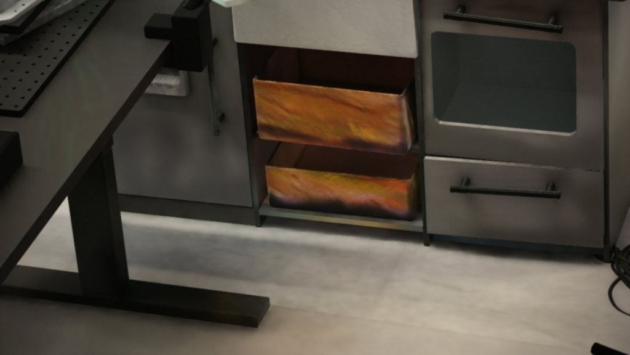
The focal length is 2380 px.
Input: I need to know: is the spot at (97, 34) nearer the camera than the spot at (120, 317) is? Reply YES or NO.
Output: YES
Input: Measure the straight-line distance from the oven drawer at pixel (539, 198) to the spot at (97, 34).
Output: It's about 1.00 meters.
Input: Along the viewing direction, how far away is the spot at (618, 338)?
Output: Around 4.22 meters.
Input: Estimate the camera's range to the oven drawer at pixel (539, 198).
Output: Roughly 4.38 meters from the viewpoint.
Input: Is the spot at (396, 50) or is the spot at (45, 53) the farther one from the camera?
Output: The spot at (396, 50), by depth.
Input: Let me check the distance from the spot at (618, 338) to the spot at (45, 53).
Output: My estimate is 1.18 meters.
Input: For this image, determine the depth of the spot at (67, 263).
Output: The spot at (67, 263) sits about 4.55 meters away.
